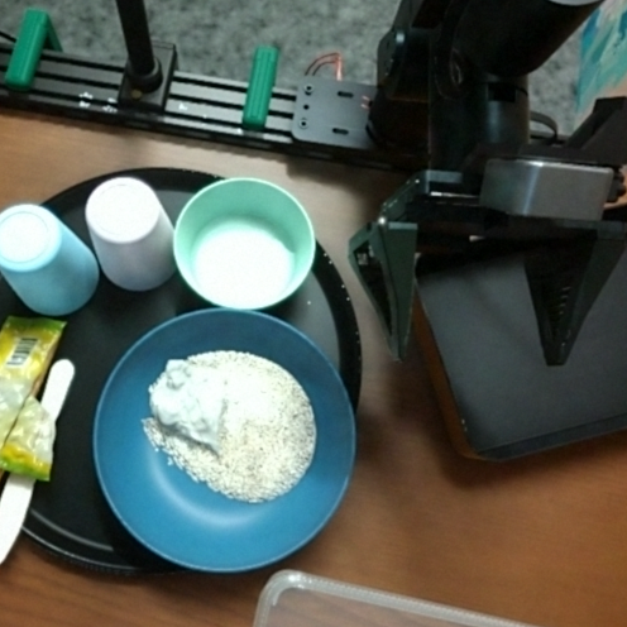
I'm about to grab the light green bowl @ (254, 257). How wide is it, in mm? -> Probably around 118 mm.
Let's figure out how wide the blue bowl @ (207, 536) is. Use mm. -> roughly 205 mm
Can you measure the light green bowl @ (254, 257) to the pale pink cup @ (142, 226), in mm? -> 124 mm or so.
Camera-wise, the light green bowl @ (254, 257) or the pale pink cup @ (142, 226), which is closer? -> The pale pink cup, it seems.
